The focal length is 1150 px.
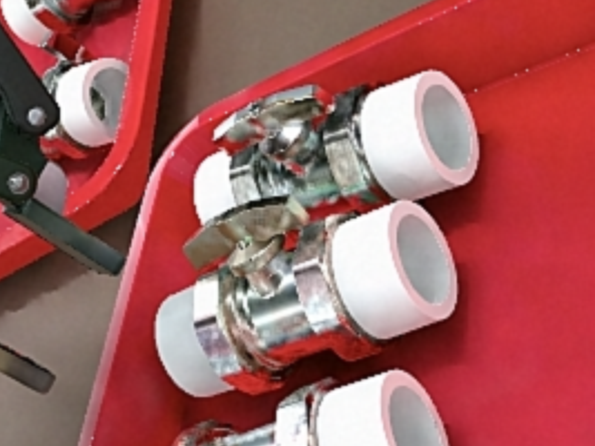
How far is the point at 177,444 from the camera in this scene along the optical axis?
1.205ft

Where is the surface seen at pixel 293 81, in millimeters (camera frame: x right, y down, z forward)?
(-2, -56, 467)

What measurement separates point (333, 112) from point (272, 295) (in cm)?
6.9

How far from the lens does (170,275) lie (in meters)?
0.476

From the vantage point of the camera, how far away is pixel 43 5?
0.673 metres

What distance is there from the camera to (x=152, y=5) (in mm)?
593

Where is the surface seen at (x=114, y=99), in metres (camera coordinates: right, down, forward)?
(-0.095, -0.064, 0.597)

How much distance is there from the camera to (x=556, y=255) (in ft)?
1.234

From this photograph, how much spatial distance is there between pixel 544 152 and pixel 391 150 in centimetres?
5.3

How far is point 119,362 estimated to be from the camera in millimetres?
445

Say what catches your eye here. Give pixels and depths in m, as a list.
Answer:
- pipe fitting (388, 248): 0.360 m

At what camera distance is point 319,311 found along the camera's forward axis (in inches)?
14.55

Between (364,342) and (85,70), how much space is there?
255 millimetres

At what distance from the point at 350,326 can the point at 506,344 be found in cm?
4.9

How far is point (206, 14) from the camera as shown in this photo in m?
0.618
